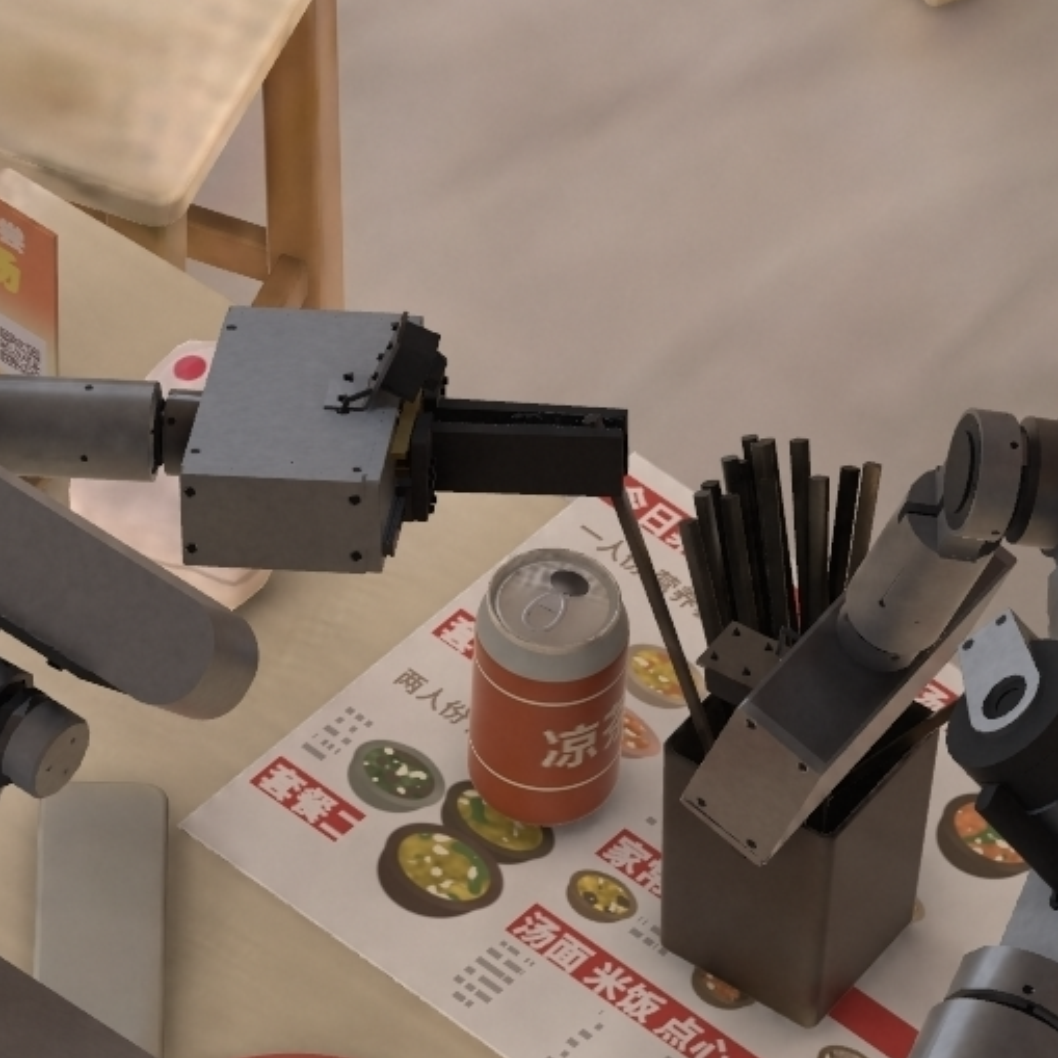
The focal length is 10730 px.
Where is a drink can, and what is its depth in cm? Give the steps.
Position in the image: (562, 630)
Endpoints: (540, 824), (556, 548)
Size in pixels = √((556 − 540)² + (824 − 548)²) = 276 px
Actual size ≈ 12.3 cm
Depth = focal length × actual size ÷ size in pixels = 10730 × 12.3 ÷ 276 = 478.2 cm
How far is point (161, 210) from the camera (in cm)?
530.0
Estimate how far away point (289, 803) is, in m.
4.624
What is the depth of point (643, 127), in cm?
595.5
